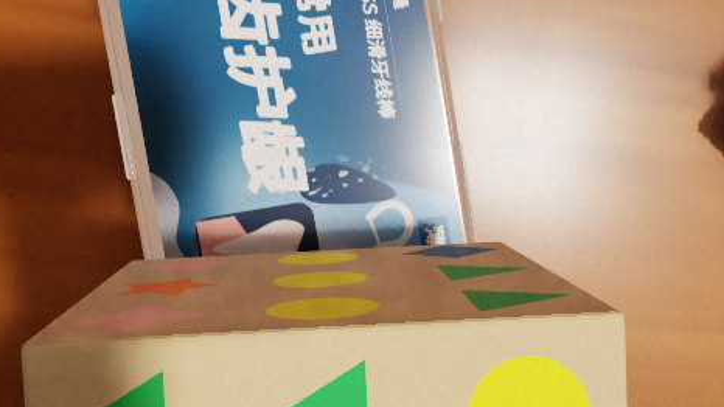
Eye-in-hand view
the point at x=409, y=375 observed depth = 0.088 m
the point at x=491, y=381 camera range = 0.088 m
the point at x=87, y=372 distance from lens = 0.086 m
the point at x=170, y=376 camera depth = 0.086 m
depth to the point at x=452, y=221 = 0.170 m
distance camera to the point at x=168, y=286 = 0.113 m
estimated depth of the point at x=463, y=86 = 0.200 m
